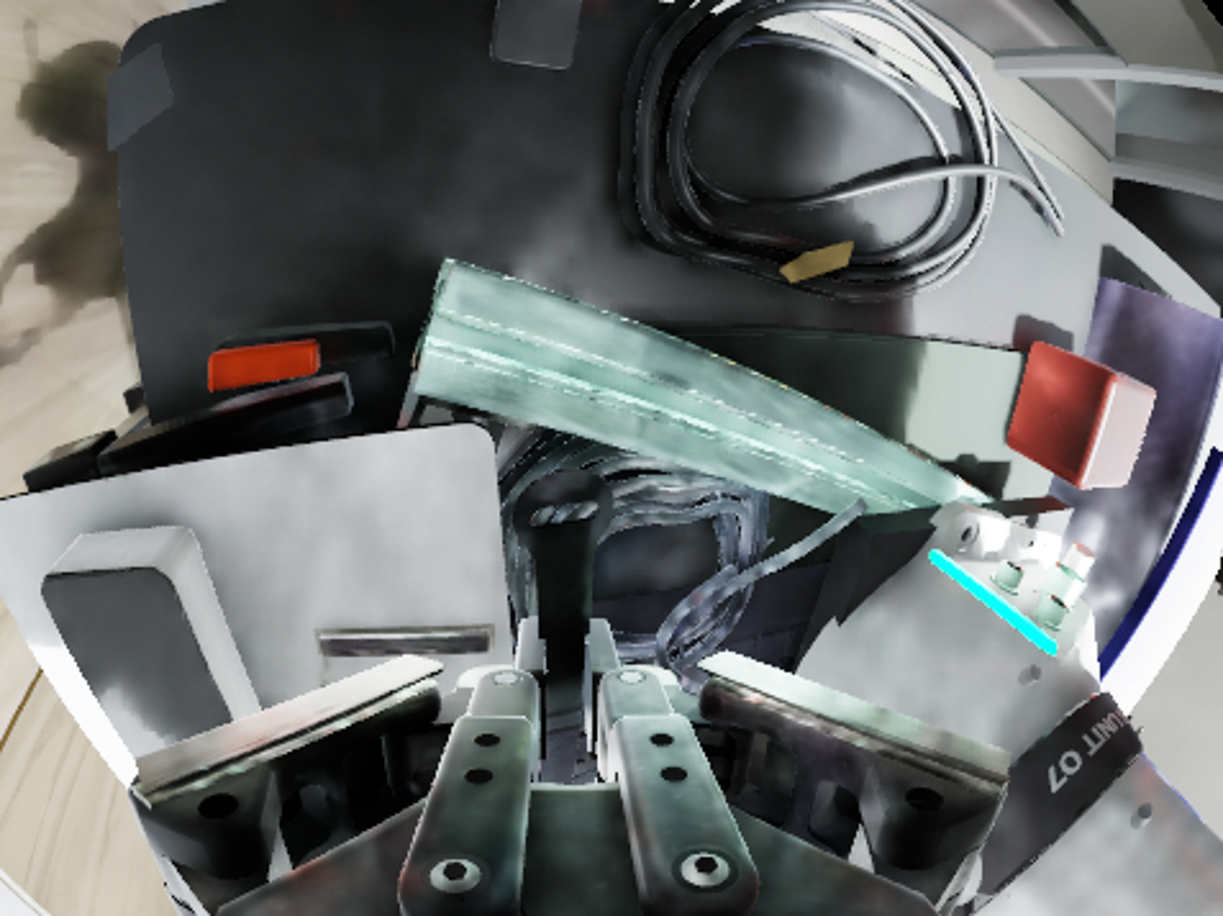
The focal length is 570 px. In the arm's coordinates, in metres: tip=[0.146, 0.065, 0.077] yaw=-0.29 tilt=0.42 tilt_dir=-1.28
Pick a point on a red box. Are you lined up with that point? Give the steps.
Red box: at (1101, 419)
Spot straight below the gripper: (512, 514)
Offset right in the picture ≈ 0.319 m
Offset up in the picture ≈ 0.050 m
Picture right, in the arm's axes = (cos(yaw), sin(yaw)) = (cos(-0.29), sin(-0.29)) = (0.958, -0.286)
Picture up, in the arm's axes = (-sin(yaw), cos(yaw)) = (0.286, 0.958)
Move = offset right × picture right + offset up × picture up = 0.319 × (0.958, -0.286) + 0.050 × (0.286, 0.958) = (0.320, -0.043) m
Target = tip + move = (0.146, 0.065) + (0.320, -0.043) = (0.466, 0.022) m
Distance to move = √(0.320² + (-0.043)²) = 0.323 m
Lined up (within 0.02 m)? 0.323 ≥ 0.02, so no
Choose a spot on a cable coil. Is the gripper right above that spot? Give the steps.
Cable coil: at (639, 134)
Spot straight below the gripper: (512, 514)
Offset right in the picture ≈ 0.049 m
Offset up in the picture ≈ 0.140 m
Picture right, in the arm's axes = (cos(yaw), sin(yaw)) = (cos(-0.29), sin(-0.29)) = (0.958, -0.286)
Picture up, in the arm's axes = (-sin(yaw), cos(yaw)) = (0.286, 0.958)
Move = offset right × picture right + offset up × picture up = 0.049 × (0.958, -0.286) + 0.140 × (0.286, 0.958) = (0.087, 0.120) m
Target = tip + move = (0.146, 0.065) + (0.087, 0.120) = (0.233, 0.185) m
Distance to move = √(0.087² + 0.120²) = 0.148 m
Lined up (within 0.02 m)? 0.148 ≥ 0.02, so no
